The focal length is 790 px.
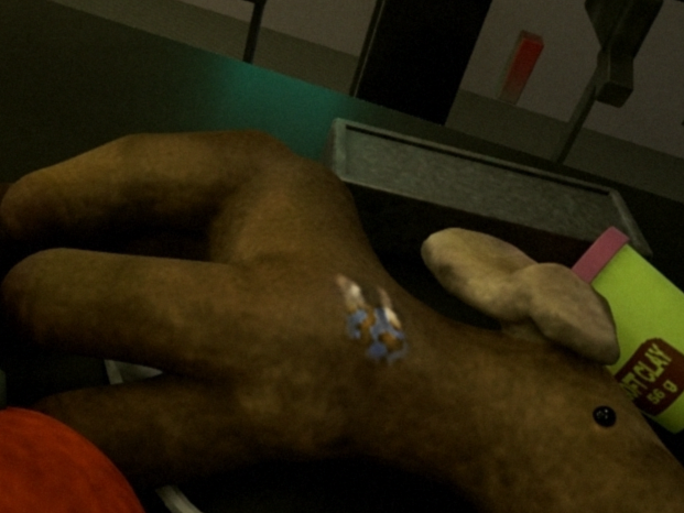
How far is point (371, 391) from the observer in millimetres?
183

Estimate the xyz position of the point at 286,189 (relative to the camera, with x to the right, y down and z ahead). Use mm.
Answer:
(-15, -19, 220)

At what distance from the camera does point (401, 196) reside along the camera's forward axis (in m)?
0.28

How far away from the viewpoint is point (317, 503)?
0.20 metres

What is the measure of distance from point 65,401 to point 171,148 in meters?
0.08

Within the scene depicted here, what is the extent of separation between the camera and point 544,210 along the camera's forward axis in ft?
1.00

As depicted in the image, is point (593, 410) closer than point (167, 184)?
Yes

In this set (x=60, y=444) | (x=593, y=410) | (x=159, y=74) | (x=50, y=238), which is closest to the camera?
(x=60, y=444)

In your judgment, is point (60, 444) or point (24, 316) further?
point (24, 316)

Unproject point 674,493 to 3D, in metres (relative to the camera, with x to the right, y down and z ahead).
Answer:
(0.069, 0.049, 0.168)

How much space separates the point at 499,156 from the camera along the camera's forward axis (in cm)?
39.6

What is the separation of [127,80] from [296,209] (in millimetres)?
176

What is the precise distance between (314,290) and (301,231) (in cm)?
2.4

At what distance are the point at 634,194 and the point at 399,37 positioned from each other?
28.6 centimetres

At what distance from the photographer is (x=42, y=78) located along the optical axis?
33.3cm

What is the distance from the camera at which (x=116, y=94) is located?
0.34 meters

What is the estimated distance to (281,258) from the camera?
195mm

